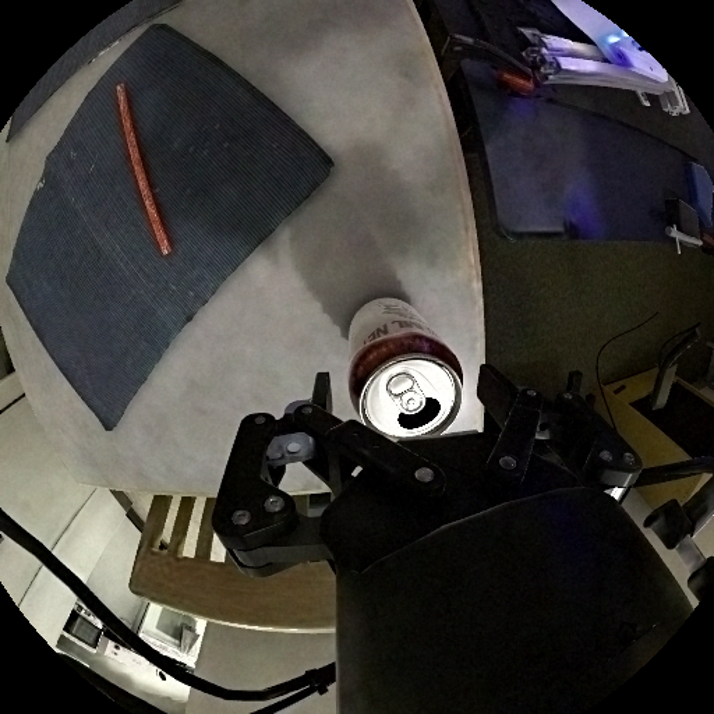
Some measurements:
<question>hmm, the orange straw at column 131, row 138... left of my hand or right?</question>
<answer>Compared with the jaws, the orange straw at column 131, row 138 is off to the left.</answer>
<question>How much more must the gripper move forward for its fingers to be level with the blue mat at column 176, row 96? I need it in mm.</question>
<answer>The forward distance from the fingertips along the gripper's axis to the blue mat at column 176, row 96 is 89 millimetres.</answer>
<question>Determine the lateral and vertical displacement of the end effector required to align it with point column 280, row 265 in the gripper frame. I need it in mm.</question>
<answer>The in-plane displacement from the gripper axis to point column 280, row 265 amounts to 91 millimetres to the left and 57 millimetres up.</answer>
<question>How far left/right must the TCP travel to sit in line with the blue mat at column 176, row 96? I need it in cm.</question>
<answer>The side offset from the fingertips to the blue mat at column 176, row 96 works out to 19.9 centimetres to the left.</answer>
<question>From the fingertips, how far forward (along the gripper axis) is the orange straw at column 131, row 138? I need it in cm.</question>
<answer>The along-axis distance from the fingertips to the orange straw at column 131, row 138 works out to 8.2 centimetres.</answer>
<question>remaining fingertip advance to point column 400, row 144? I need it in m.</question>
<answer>The axial distance from the jaws to point column 400, row 144 is 0.091 metres.</answer>
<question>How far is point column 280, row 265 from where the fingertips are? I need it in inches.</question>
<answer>The distance separating point column 280, row 265 from the fingertips is 5.6 inches.</answer>
